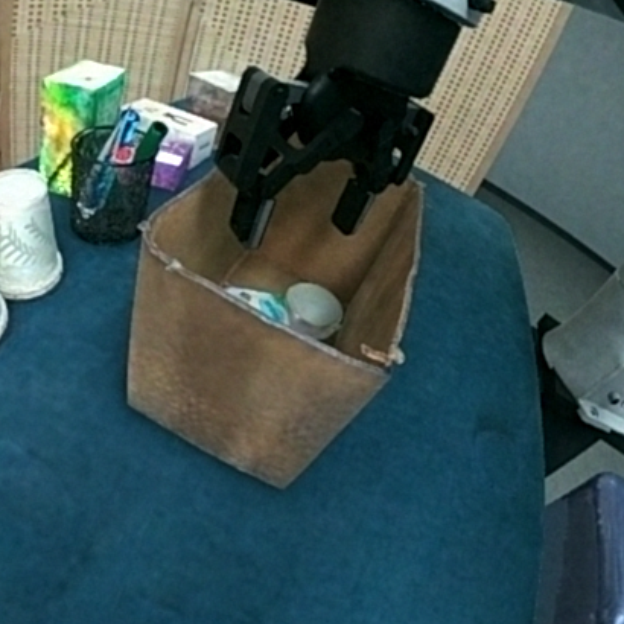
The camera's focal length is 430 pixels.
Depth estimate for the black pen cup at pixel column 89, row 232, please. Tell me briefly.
I'd say 15.2 inches.

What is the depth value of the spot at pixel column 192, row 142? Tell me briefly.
Depth: 20.1 inches.

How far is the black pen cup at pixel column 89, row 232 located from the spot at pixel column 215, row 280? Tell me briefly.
Approximately 6.0 inches.

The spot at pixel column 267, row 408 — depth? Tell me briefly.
8.8 inches or so.

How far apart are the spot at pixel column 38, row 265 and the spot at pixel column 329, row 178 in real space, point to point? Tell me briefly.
I get 10.5 inches.

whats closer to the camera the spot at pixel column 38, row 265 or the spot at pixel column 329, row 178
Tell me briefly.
I'd say the spot at pixel column 38, row 265.

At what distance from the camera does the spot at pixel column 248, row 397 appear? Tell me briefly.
8.8 inches from the camera.

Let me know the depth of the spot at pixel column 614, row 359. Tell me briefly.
16.7 inches or so.

